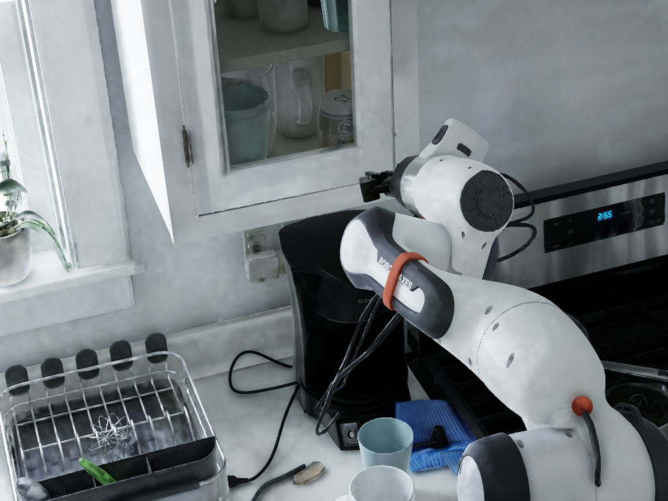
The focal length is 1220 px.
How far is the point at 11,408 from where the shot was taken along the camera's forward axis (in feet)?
6.81

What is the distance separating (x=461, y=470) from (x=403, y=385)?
0.98m

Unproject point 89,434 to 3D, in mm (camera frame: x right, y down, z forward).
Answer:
(-413, 311, 2065)

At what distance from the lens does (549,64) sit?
221.3cm

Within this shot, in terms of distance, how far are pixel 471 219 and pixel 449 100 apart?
812mm

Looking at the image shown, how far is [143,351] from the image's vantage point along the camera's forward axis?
2220 mm

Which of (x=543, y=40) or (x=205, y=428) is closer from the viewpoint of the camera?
(x=205, y=428)

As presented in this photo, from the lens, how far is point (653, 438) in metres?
1.16

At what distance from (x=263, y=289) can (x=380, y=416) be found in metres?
0.35

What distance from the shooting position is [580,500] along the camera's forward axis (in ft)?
3.65

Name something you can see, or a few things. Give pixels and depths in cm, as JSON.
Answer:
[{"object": "power cord", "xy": [232, 480], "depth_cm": 201.0}, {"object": "potted orchid", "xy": [12, 233], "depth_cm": 202.2}, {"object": "stove grate", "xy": [479, 430], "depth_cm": 204.9}, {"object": "brown block", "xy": [308, 475], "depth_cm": 201.9}, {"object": "metal whisk", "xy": [130, 437], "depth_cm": 196.8}]

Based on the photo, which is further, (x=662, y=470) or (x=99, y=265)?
(x=99, y=265)

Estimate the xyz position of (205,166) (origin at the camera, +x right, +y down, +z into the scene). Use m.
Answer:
(-0.181, -0.119, 1.717)

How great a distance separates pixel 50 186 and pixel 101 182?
12.2 centimetres

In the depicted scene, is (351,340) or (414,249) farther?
(351,340)

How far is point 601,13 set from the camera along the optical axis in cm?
219.3

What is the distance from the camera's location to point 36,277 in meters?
2.07

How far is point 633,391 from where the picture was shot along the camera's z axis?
6.267 ft
